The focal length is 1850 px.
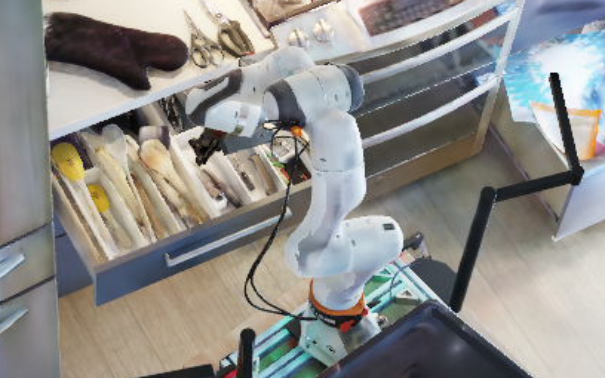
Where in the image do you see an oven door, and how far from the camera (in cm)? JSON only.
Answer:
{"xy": [455, 113], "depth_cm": 528.5}

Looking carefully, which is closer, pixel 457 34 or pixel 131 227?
pixel 131 227

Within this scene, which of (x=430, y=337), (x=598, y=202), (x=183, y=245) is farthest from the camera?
(x=598, y=202)

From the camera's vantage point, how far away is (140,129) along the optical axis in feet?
14.815

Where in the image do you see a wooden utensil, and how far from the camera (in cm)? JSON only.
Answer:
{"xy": [186, 215], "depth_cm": 445.3}

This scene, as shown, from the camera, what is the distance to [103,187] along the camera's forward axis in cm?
450.8

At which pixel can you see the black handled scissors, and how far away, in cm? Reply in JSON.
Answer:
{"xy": [196, 30], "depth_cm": 460.5}

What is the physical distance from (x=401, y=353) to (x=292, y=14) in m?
1.012

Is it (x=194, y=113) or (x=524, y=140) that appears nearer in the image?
(x=194, y=113)

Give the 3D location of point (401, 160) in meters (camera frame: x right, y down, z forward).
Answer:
(0.284, -0.081, 5.341)

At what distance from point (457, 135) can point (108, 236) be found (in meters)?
1.369

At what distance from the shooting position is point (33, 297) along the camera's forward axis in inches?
177.64

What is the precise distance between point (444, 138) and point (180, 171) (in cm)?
108.7

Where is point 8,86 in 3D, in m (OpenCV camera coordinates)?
(-0.605, -0.210, 3.813)

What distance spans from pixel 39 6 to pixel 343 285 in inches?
35.06

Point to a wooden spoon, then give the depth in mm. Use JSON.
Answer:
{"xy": [113, 147], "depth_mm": 4507}

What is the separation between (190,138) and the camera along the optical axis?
4.593 meters

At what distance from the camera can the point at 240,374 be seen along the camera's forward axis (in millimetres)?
3978

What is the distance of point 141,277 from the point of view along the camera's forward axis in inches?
172.00

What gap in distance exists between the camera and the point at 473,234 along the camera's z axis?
402.9cm

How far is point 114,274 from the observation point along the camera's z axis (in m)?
4.293
